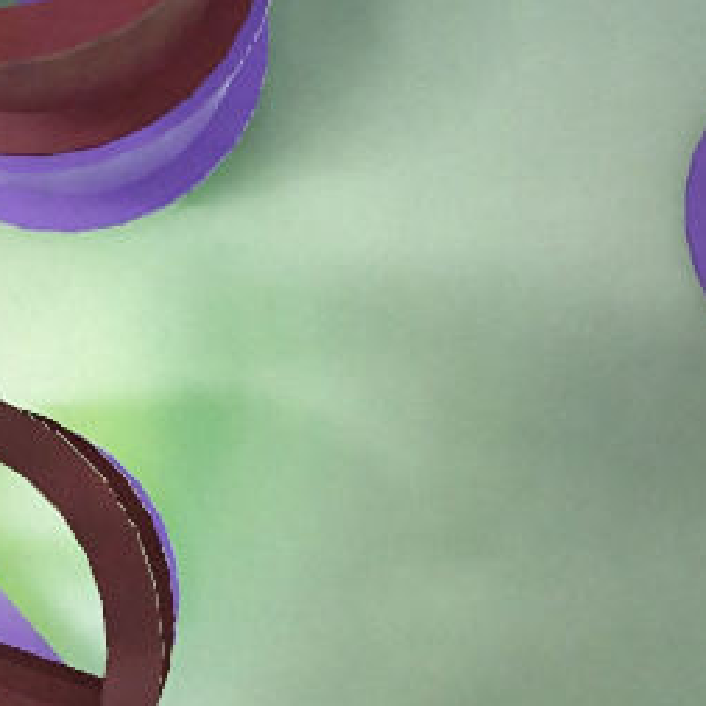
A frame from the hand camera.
what is distance of the spot at (29, 166) to the camera
Reply in plain English. Answer: It's 278mm away.
what is distance of the spot at (57, 4) to the camera
Reply in plain English. Answer: It's 220mm away.
what is distance of the spot at (43, 481) to the camera
Reply in plain English. Answer: It's 225mm away.
